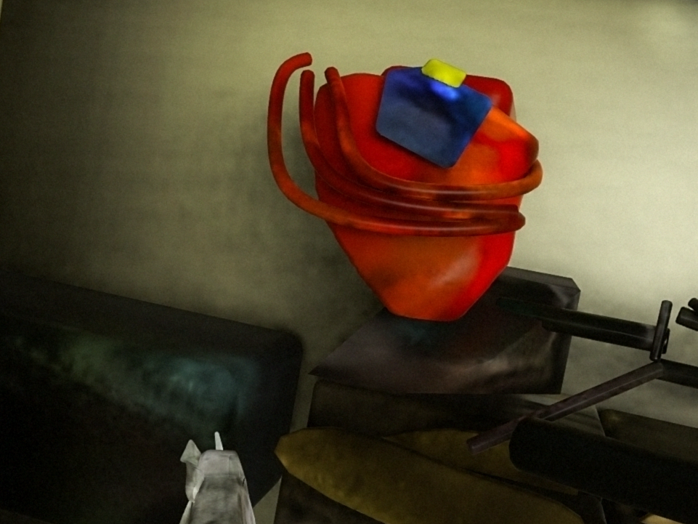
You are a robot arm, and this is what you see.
1. Forward gap along the gripper's pointing direction between gripper tips and the point at (260, 323)?
Approx. 27.9 cm.
2. how far in front of the tool tip is the point at (94, 507), along the approach
Approx. 16.6 cm.
3. From the wrist camera view, how far is the point at (408, 302) from the fingertips?
Approx. 12.3 cm.
4. Is the point at (260, 323) left or right of the robot hand?
Left.
5. Where do I need to move, side to side and up and down, to be pointing at the point at (94, 507)?
Left 12.2 cm, then down 8.6 cm.
